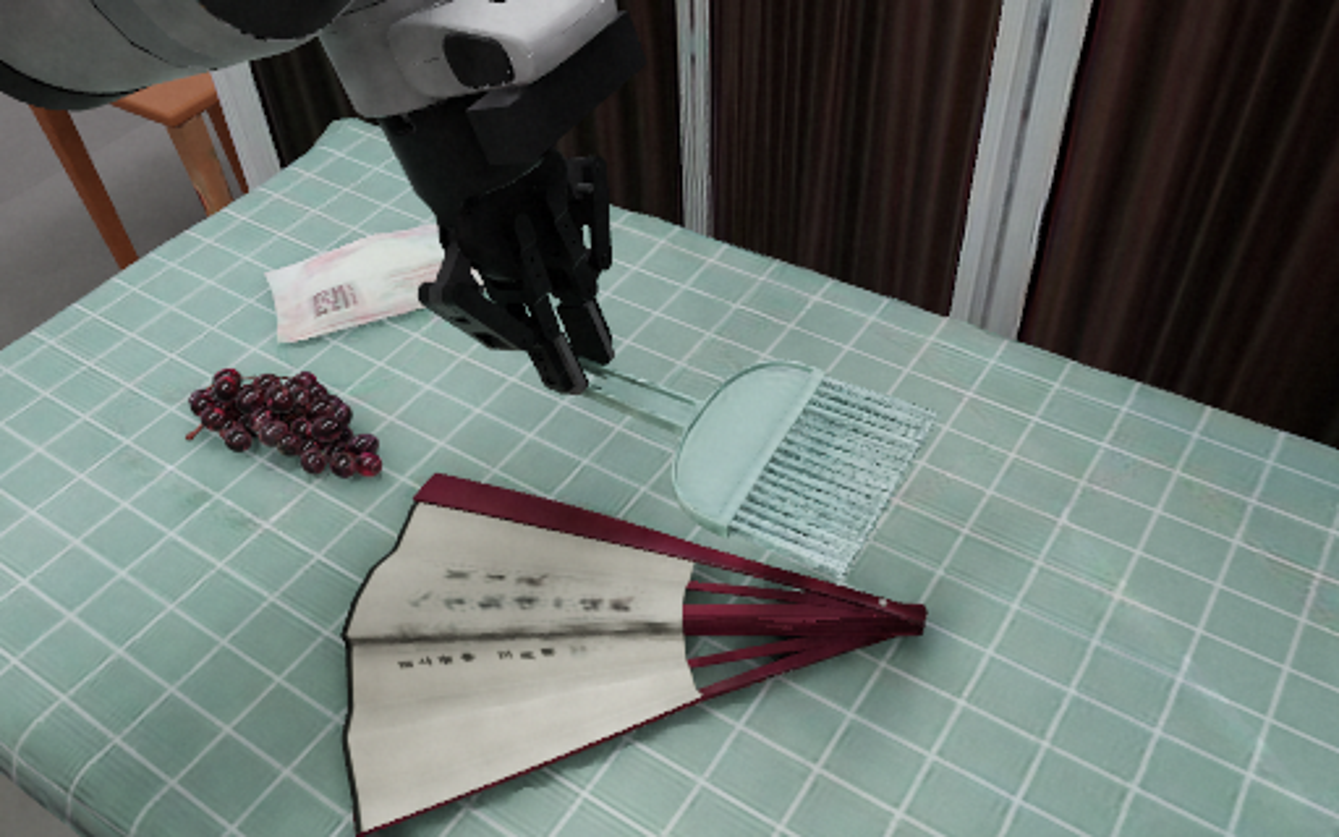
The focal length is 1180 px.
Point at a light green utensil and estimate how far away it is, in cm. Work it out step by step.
Pixel: (736, 469)
Endpoints: (586, 388), (892, 496)
Size in pixels = √((892 - 586)² + (496 - 388)²) = 324 px
Actual size ≈ 16.9 cm
Distance from the camera = focal length · actual size / size in pixels = 1180 · 16.9 / 324 = 61.5 cm
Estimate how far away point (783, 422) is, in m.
0.60
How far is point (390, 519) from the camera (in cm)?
76.0
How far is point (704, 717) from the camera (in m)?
0.65
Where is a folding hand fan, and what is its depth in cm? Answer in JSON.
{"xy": [529, 595], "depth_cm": 68.1}
